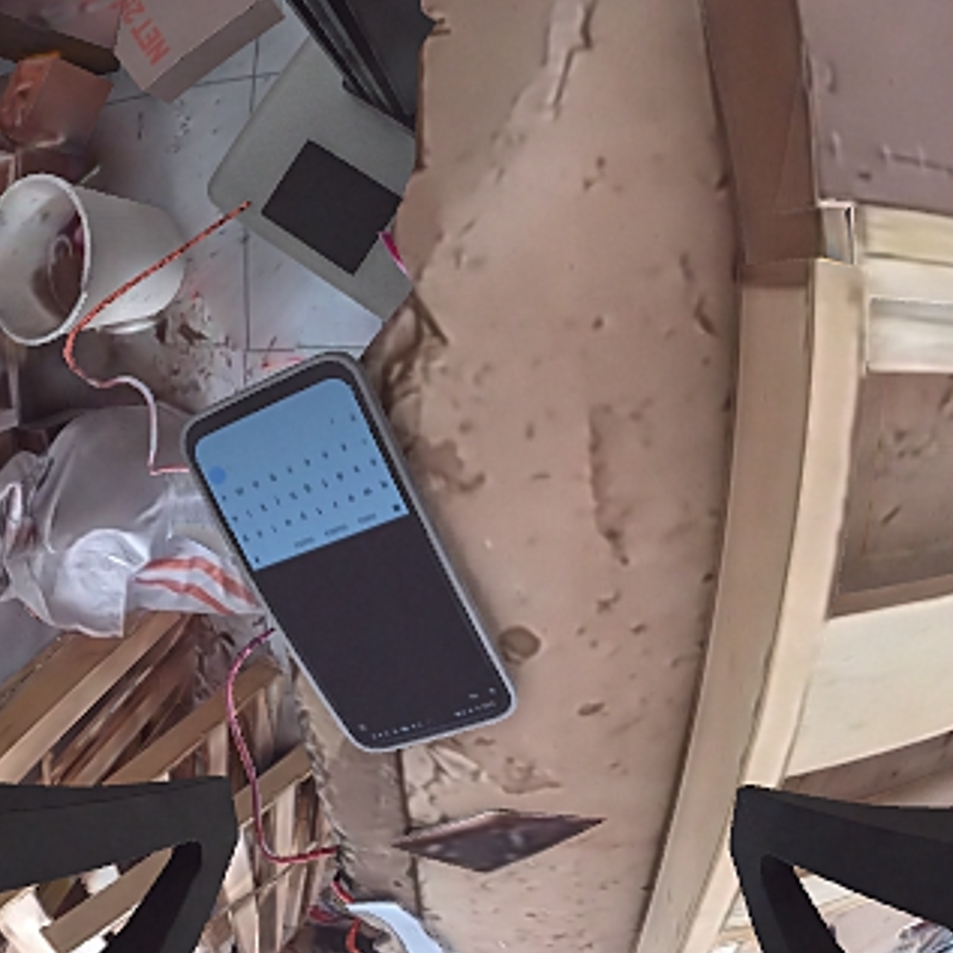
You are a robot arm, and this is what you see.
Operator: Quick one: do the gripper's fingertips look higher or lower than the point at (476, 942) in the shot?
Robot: The gripper's fingertips are higher in the shot.
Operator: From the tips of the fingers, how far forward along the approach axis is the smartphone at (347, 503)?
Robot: It's 5.1 inches.
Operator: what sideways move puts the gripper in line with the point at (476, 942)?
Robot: Roughly 0.7 inches left for the point at (476, 942).
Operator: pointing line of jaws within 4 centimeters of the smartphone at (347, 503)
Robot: No.
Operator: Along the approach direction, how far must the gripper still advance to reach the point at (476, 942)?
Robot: I'd say 9.2 inches.
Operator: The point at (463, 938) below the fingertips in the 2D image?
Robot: Yes.
